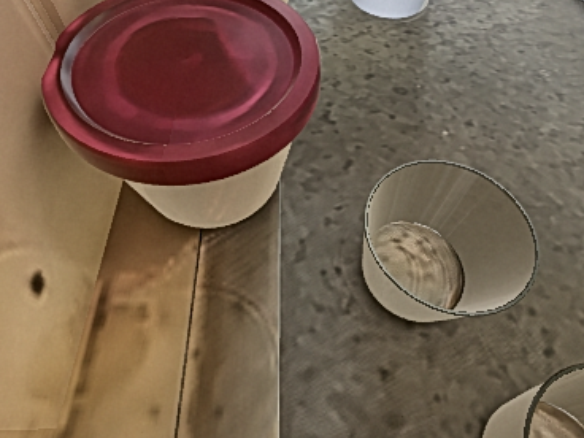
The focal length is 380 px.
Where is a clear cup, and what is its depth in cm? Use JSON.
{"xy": [457, 254], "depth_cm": 21.7}
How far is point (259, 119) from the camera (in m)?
0.10
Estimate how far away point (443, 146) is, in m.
0.26
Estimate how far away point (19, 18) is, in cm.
9.5
